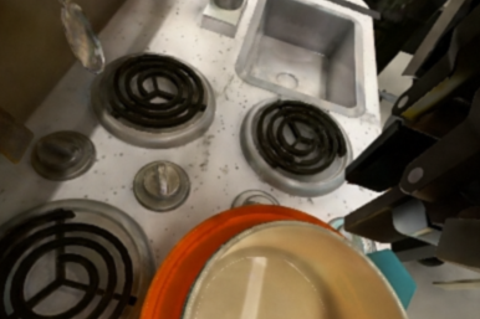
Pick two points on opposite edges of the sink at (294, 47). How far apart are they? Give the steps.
Actual size ≈ 18.7 cm
Endpoints: (246, 31), (364, 70)
Size in pixels = sqrt((364 - 246)^2 + (70 - 31)^2) = 124 px
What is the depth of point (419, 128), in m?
0.089
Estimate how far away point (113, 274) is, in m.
0.172
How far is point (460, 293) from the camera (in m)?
0.866
